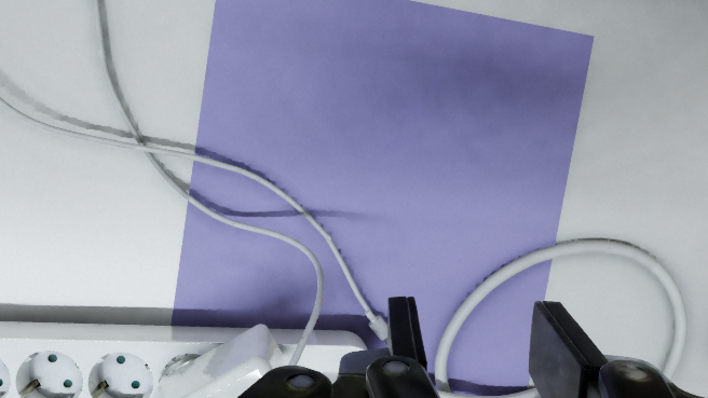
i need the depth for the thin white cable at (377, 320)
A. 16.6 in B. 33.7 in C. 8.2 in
A

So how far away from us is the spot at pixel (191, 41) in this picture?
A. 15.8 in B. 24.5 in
A

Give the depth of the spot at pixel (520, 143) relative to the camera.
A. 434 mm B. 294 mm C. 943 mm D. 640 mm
A

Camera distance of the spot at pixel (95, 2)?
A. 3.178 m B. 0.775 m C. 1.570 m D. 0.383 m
D

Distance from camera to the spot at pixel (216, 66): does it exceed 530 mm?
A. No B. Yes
A

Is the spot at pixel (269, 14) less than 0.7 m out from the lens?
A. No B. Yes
B

